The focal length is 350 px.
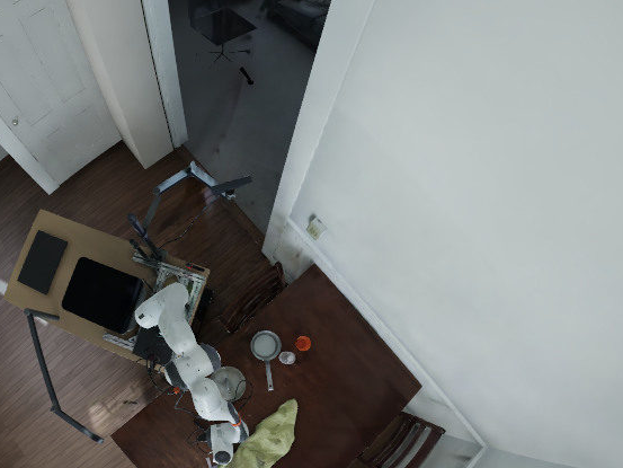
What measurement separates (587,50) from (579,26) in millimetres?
42

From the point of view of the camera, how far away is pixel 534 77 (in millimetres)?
521

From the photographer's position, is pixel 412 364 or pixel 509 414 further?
pixel 412 364

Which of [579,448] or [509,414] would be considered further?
[509,414]

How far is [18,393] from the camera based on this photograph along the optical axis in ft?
6.093

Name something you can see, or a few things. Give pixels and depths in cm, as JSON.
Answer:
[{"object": "laptop", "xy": [41, 261], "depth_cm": 156.4}, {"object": "silver saucepan", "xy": [264, 344], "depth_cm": 175.4}, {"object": "black rounded box", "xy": [98, 281], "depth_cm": 146.1}, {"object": "olive green cloth", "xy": [266, 444], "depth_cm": 154.5}]

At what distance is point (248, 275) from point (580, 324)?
2258 mm

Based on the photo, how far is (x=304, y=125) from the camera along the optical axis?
1191 millimetres

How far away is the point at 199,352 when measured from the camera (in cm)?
115.8

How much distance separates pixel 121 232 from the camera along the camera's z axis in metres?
2.508

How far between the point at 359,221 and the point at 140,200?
2.068m

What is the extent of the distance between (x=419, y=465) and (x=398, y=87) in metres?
1.799

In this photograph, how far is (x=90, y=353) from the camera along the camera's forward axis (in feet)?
7.033

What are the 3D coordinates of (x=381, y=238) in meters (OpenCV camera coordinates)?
(0.267, 0.016, 1.309)

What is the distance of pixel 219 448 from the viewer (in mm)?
1203

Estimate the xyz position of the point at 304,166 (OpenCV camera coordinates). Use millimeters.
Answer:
(-25, -271, 1377)

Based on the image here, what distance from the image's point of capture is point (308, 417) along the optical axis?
1.675 metres

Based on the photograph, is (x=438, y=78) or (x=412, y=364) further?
(x=412, y=364)
